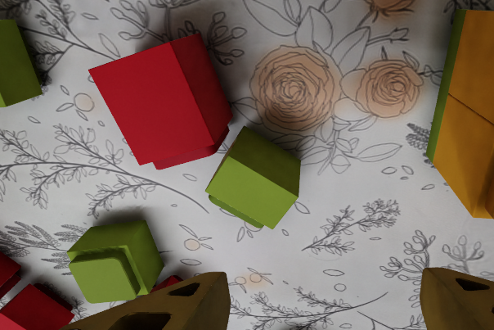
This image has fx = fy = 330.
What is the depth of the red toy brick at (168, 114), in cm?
11.8
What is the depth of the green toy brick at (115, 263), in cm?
16.3
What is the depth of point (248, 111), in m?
0.150
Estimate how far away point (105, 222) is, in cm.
17.6
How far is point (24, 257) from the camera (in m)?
0.187
